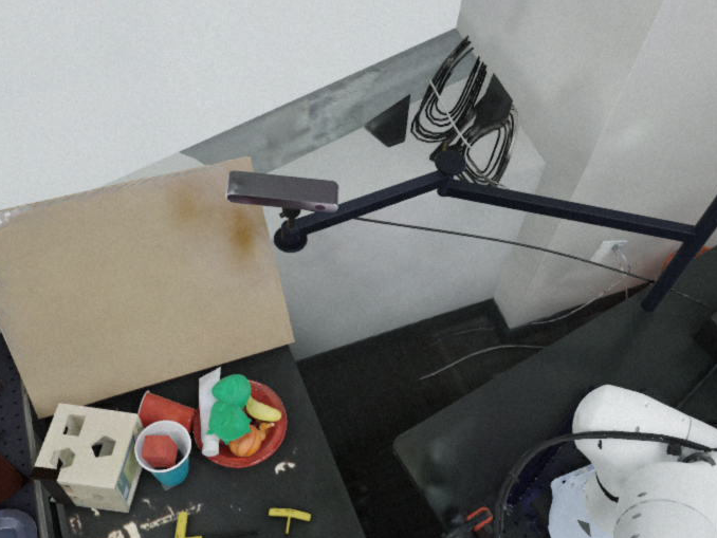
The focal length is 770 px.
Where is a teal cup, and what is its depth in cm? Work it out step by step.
Position in the image: (170, 475)
Edges: (143, 430), (188, 468)
Size in the image = √((188 − 143)² + (468 − 430)²) = 59 px
Physical size ≈ 11.4 cm
Distance from the camera = focal length × physical size ÷ size in the image = 770 × 11.4 ÷ 59 = 148.8 cm
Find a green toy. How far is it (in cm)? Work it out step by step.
Position in the image: (226, 392)
Edges: (226, 444), (235, 374)
Size in the image = √((235 − 226)² + (444 − 374)²) = 71 px
Physical size ≈ 13.3 cm
Distance from the camera = focal length × physical size ÷ size in the image = 770 × 13.3 ÷ 71 = 144.2 cm
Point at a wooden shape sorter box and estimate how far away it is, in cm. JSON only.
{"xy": [73, 481], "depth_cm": 130.5}
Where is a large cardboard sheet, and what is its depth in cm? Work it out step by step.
Position in the image: (152, 272)
Edges: (99, 188), (147, 386)
Size in the image = √((147 − 99)² + (386 − 188)²) = 204 px
Physical size ≈ 40.3 cm
Distance from the camera = focal length × physical size ÷ size in the image = 770 × 40.3 ÷ 204 = 152.1 cm
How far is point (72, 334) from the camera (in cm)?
143.7
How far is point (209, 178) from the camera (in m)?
1.429
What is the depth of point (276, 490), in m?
1.479
